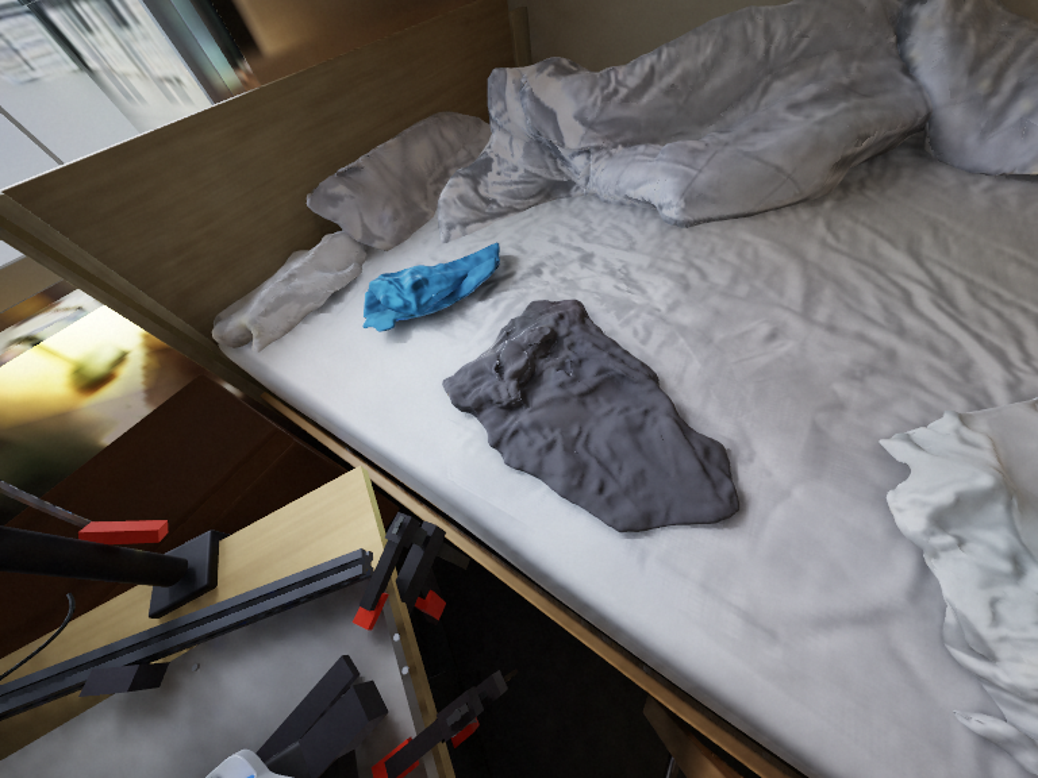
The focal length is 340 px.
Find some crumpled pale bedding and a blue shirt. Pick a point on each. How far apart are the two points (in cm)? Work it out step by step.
Crumpled pale bedding: pixel (257, 316), depth ~ 74.7 cm
Blue shirt: pixel (418, 281), depth ~ 68.7 cm
Offset in the image plane ~ 38.1 cm
Depth offset = 74.7 - 68.7 = 6.0 cm
Straight-line distance = sqrt(offset in the image plane**2 + depth offset**2) = sqrt(38.1**2 + 6.0**2) = 38.6 cm
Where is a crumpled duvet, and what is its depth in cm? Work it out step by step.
Pixel: (704, 107)
Opposite edges: (720, 16), (751, 215)
Apparent span = sqrt((751 - 720)**2 + (215 - 16)**2) = 201 px
Actual span ~ 45.1 cm
Distance = focal length * actual span / apparent span = 340 * 45.1 / 201 = 76.3 cm
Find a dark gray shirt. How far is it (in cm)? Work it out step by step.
Pixel: (611, 403)
Opposite edges: (500, 332), (679, 525)
Apparent span = sqrt((679 - 500)**2 + (525 - 332)**2) = 263 px
Actual span ~ 42.4 cm
Distance = focal length * actual span / apparent span = 340 * 42.4 / 263 = 54.8 cm
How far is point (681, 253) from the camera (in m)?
0.736
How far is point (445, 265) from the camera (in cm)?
75.1
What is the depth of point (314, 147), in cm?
87.4
